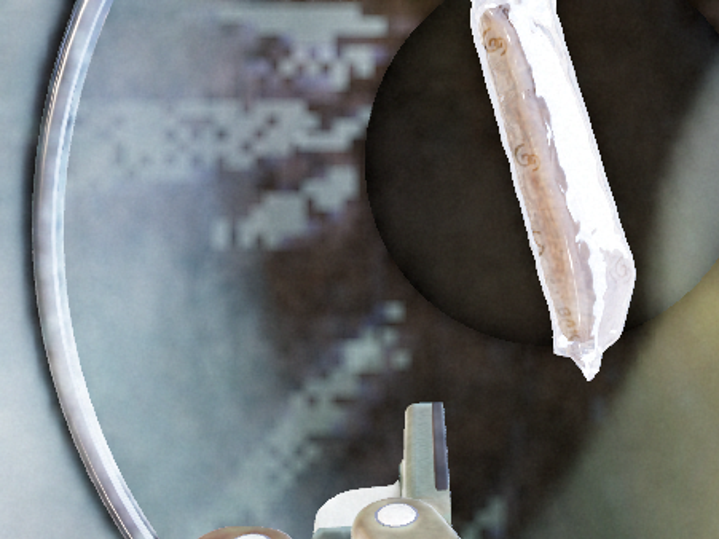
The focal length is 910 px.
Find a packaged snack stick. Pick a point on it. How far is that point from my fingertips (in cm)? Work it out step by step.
Where the fingertips would meet: pixel (585, 436), depth ≈ 16.8 cm
Packaged snack stick: pixel (518, 40), depth ≈ 34.1 cm
Forward = object depth − fingertip depth = 34.1 − 16.8 = 17.3 cm
Right of the fingertips ≈ 0.9 cm
Down from the fingertips ≈ -12.3 cm
Distance = √(forward² + right² + down²) = √(17.3² + 0.9² + (-12.3)²) = 21.2 cm
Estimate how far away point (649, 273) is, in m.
0.395
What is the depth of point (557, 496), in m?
0.314
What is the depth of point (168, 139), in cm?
23.3
